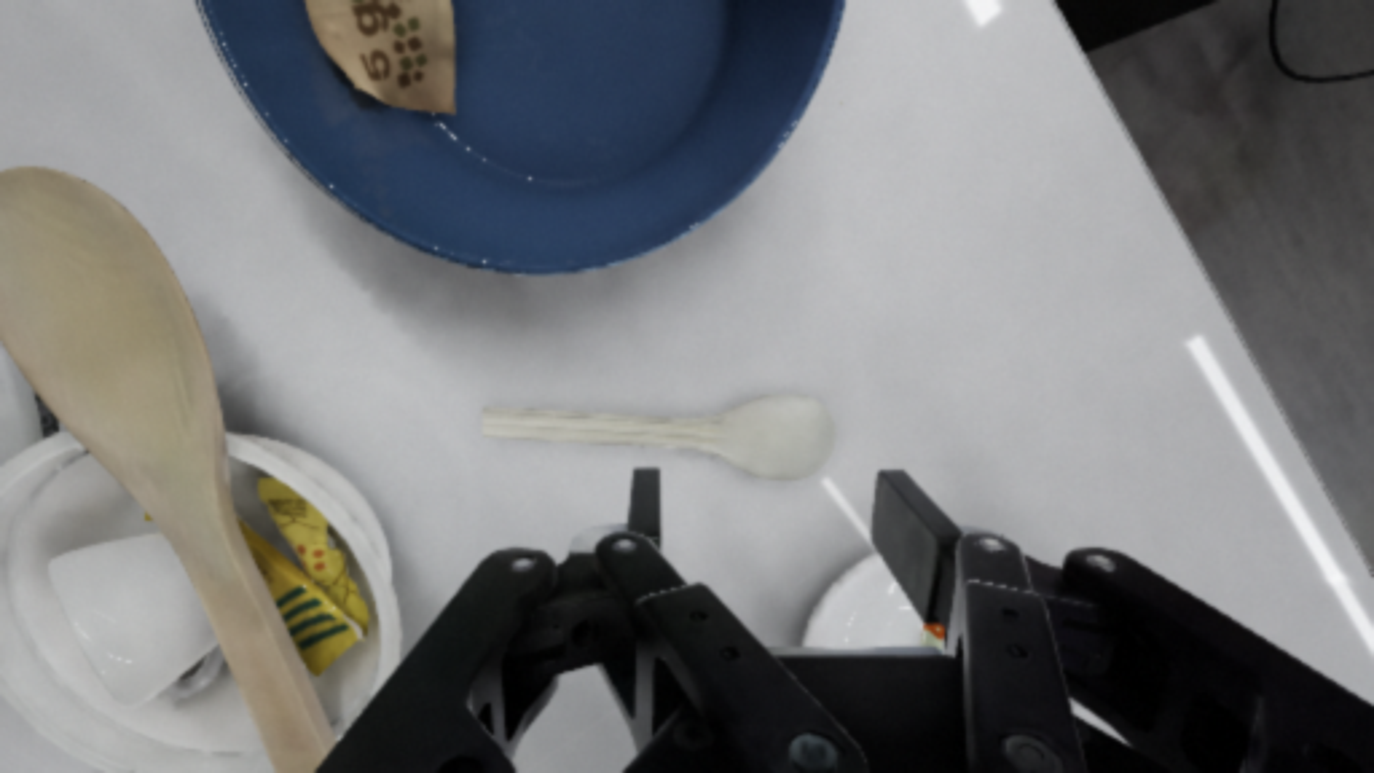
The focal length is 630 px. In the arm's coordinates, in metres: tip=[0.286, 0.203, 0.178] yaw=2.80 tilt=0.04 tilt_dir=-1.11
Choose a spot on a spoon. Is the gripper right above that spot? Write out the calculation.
Spoon: pixel (750, 444)
Where the gripper would land: (730, 398)
Offset right in the image ≈ 0.008 m
Offset up in the image ≈ -0.017 m
Image right, in the arm's axes = (cos(yaw), sin(yaw)) = (cos(2.80), sin(2.80)) = (-0.942, 0.335)
Image up, in the arm's axes = (-sin(yaw), cos(yaw)) = (-0.335, -0.942)
Move = offset right · image right + offset up · image up = 0.008 · (-0.942, 0.335) + (-0.017) · (-0.335, -0.942) = (-0.002, 0.019) m
Goal = tip + move = (0.286, 0.203) + (-0.002, 0.019) = (0.284, 0.222) m
Length of the move = √((-0.002)² + 0.019²) = 0.019 m
Lined up (within 0.02 m)? 0.019 < 0.02, so yes
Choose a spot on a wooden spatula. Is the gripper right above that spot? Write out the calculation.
Wooden spatula: pixel (135, 355)
Where the gripper would land: (730, 398)
Offset right in the image ≈ -0.193 m
Offset up in the image ≈ 0.028 m
Image right, in the arm's axes = (cos(yaw), sin(yaw)) = (cos(2.80), sin(2.80)) = (-0.942, 0.335)
Image up, in the arm's axes = (-sin(yaw), cos(yaw)) = (-0.335, -0.942)
Move = offset right · image right + offset up · image up = -0.193 · (-0.942, 0.335) + 0.028 · (-0.335, -0.942) = (0.172, -0.091) m
Goal = tip + move = (0.286, 0.203) + (0.172, -0.091) = (0.458, 0.112) m
Length of the move = √(0.172² + (-0.091)²) = 0.195 m
Lined up (within 0.02 m)? 0.195 ≥ 0.02, so no
